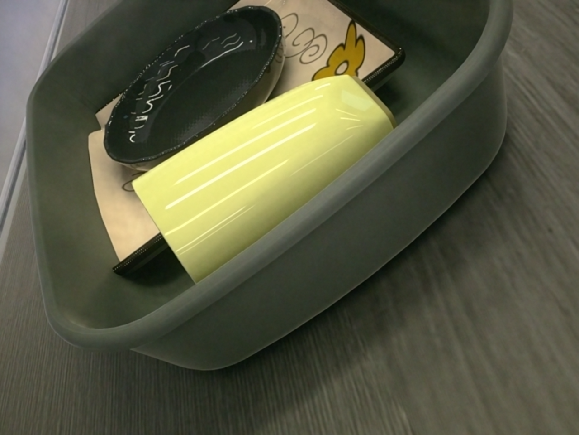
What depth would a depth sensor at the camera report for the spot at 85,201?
Roughly 41.5 centimeters from the viewpoint.
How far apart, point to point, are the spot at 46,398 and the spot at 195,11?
Approximately 32.3 centimeters.
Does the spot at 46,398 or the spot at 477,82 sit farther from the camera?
The farther one is the spot at 46,398.
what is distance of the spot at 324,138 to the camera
Roughly 27.0 centimeters.
